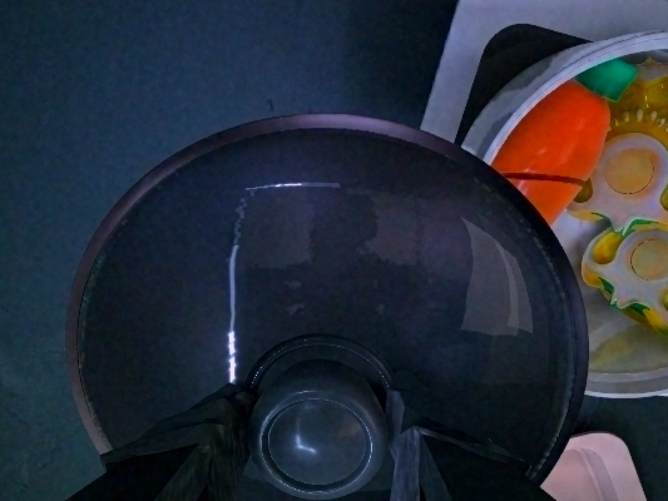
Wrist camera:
Question: What's the depth to the spot at pixel x=173, y=269? Reply in plain English.
Answer: Maybe 0.126 m.

Question: does the spot at pixel x=291, y=184 sit closer to the lens than the spot at pixel x=78, y=177 does
True or false?
Answer: True.

Question: In terms of distance from the camera, does the spot at pixel x=455, y=247 exceed the spot at pixel x=89, y=142? True or false?
Answer: False.

Question: need distance the spot at pixel x=173, y=269 to the spot at pixel x=89, y=142
Reply in plain English.
Answer: Looks like 0.174 m.

Question: Let me know the depth of the spot at pixel x=439, y=474. Reply in plain English.
Answer: 0.087 m, roughly.

Question: Tell me how far into the scene the spot at pixel x=466, y=435 sits, measured from the camera. Reply in plain English.
Answer: About 0.099 m from the camera.

